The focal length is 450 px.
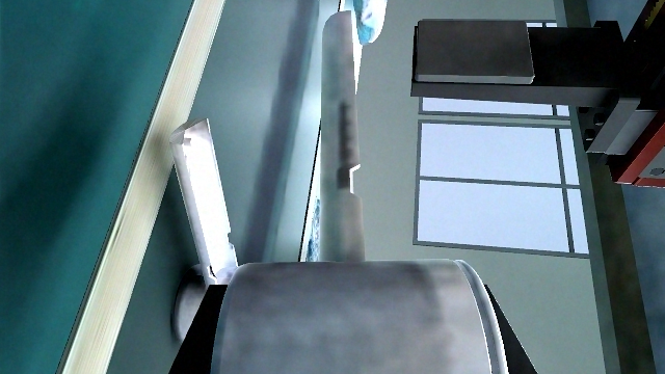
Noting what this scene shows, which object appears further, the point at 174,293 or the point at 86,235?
the point at 174,293

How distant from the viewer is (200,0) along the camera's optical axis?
293mm

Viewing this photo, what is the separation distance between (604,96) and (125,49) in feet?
0.67

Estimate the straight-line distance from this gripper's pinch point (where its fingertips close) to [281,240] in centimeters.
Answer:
43.4

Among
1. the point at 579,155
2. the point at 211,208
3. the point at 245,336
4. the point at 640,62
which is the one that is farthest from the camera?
the point at 579,155

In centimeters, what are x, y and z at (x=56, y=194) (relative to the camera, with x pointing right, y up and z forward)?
(-11.1, -0.3, 18.1)

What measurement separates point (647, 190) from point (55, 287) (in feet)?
2.03

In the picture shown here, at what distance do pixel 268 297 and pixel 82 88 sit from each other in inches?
5.87

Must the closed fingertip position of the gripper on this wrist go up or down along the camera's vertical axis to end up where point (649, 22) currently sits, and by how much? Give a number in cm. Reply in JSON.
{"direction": "up", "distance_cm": 8.9}

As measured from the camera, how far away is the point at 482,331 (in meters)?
0.09

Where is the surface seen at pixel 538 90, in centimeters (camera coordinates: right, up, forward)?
(6.5, 3.0, 14.2)

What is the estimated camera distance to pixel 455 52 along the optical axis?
147mm

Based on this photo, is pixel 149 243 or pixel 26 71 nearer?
pixel 26 71

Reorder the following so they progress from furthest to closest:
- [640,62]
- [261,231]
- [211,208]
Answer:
[261,231] → [211,208] → [640,62]

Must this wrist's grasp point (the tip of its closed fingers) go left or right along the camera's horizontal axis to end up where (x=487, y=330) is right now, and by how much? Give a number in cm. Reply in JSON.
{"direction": "right", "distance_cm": 2.7}

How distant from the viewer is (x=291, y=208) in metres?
0.60

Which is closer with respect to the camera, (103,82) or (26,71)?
(26,71)

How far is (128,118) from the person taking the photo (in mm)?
225

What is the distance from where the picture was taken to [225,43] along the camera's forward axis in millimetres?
348

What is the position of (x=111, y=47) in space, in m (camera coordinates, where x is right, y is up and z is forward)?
(-0.102, 0.065, 0.209)

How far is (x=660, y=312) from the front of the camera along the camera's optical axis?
1.666 feet

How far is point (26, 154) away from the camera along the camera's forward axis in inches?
6.50

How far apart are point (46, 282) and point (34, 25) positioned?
0.10m

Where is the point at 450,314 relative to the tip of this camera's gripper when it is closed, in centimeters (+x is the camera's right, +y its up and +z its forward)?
(2.0, 1.4, -3.5)

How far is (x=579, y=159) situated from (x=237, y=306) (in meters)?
0.69

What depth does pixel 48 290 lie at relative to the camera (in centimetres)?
18.0

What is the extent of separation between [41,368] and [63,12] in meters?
0.14
